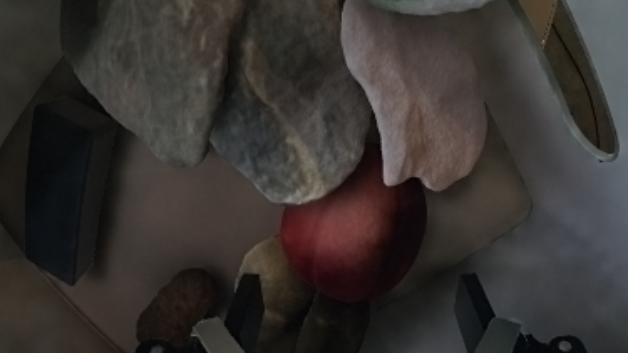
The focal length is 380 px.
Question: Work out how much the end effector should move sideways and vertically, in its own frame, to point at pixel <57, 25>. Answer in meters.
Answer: 0.166 meters to the left, 0.122 meters up

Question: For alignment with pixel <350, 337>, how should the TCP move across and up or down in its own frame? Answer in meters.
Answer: 0.004 meters to the left, 0.047 meters down

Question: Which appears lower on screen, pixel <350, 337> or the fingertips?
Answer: Pixel <350, 337>

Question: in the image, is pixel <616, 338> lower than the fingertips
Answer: Yes

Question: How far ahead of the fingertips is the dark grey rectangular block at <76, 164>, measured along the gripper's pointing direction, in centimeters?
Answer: About 3.9 centimeters

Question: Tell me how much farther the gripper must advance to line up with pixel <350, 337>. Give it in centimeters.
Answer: About 0.6 centimeters

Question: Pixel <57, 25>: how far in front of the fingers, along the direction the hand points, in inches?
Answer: About 1.5 inches

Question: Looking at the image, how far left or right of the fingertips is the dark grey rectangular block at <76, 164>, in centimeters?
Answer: 16.8 centimeters to the left

